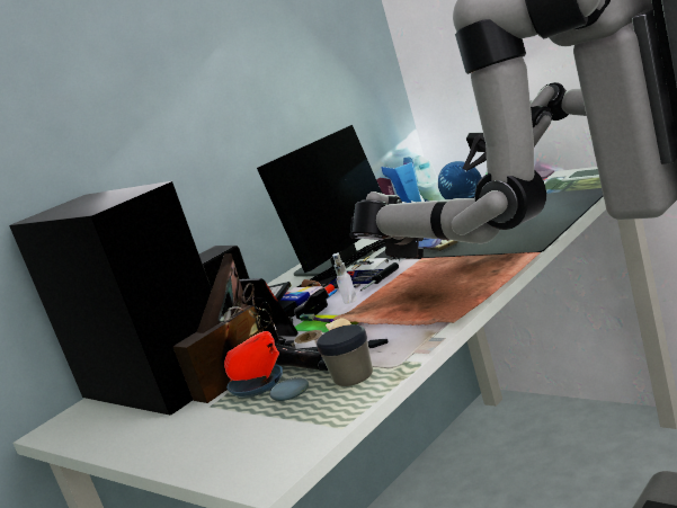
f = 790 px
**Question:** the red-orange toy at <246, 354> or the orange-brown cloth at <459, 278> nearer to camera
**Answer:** red-orange toy

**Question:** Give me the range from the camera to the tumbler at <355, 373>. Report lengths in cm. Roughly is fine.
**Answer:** 126

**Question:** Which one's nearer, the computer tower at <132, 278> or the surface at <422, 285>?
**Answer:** computer tower at <132, 278>

